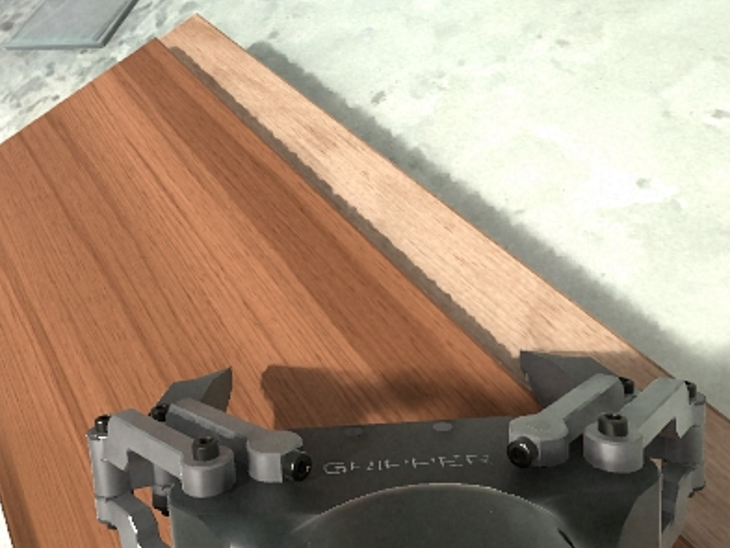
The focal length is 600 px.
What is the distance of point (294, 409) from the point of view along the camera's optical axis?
22.2 cm

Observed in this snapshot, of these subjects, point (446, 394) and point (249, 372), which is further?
point (249, 372)

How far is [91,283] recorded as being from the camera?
27.9 cm

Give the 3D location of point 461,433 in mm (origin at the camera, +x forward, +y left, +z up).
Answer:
(134, -21, -35)

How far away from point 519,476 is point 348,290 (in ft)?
0.446

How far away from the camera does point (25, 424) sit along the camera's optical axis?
0.809ft

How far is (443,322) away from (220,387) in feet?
0.277

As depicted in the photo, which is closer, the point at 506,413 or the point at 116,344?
the point at 506,413

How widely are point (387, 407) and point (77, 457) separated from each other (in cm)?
12.6

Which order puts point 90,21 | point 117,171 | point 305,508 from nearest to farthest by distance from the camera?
point 305,508 < point 117,171 < point 90,21

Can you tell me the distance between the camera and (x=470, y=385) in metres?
0.211

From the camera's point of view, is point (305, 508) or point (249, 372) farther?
point (249, 372)

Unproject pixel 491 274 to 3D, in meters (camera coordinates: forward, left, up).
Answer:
(0.248, -0.051, 0.000)

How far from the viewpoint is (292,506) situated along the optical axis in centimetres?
10.7

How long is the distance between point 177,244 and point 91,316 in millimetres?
51

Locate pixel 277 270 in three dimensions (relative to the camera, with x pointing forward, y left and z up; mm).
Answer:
(257, 38, 2)

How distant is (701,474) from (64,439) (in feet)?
0.725

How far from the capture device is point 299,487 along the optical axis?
114mm

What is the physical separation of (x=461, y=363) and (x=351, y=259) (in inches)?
2.53

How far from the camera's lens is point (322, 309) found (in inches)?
9.49

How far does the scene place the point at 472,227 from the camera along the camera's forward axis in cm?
26.2

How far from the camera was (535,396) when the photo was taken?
8.07 inches

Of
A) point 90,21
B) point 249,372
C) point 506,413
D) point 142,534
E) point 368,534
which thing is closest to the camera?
point 368,534
